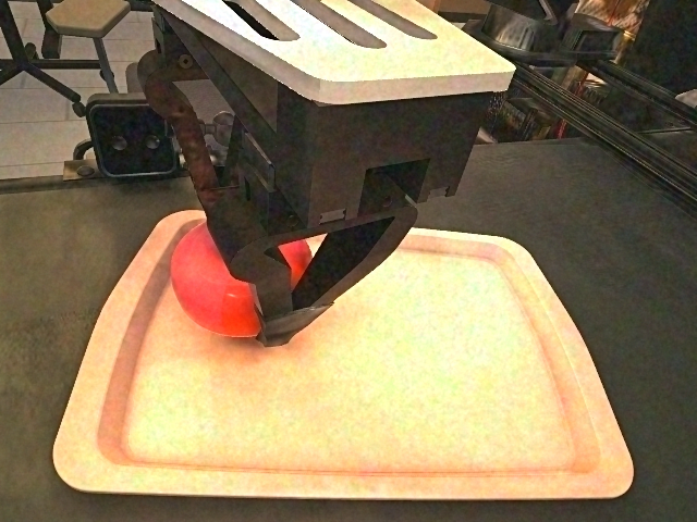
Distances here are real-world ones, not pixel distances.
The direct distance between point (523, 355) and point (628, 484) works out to 2.6 in.
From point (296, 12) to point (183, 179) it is 8.6 in.
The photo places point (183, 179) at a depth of 11.0 in.
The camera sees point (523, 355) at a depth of 8.4 in.
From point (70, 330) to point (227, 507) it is 4.2 in.
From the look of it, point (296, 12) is 3.2 in from the camera.
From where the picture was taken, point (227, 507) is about 5.8 in away.
